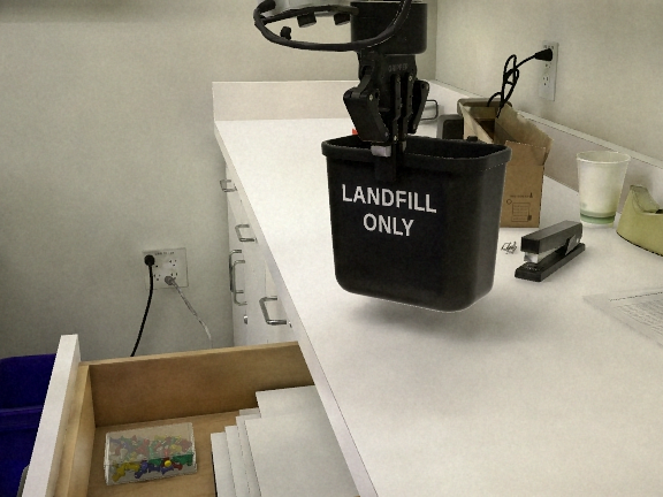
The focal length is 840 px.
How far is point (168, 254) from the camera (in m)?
2.334
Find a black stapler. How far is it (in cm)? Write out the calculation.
Pixel: (554, 249)
Edge pixels: (541, 230), (555, 270)
Size in pixels = √((555 - 541)² + (270 - 230)²) = 42 px
Real size ≈ 5.8 cm
Distance from the camera = focal length × real size / size in pixels = 840 × 5.8 / 42 = 116.0 cm
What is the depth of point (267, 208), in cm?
139.5
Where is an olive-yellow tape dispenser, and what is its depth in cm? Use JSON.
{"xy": [639, 219], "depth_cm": 123.6}
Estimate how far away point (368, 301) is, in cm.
99.7
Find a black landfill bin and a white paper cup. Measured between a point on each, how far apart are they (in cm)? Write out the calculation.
Black landfill bin: at (426, 237), depth ≈ 85.3 cm
White paper cup: at (599, 166), depth ≈ 128.0 cm
Difference in the image plane ≈ 29.3 cm
Depth difference = 128.0 - 85.3 = 42.7 cm
Distance = √(difference in the image plane² + depth difference²) = √(29.3² + 42.7²) = 51.8 cm
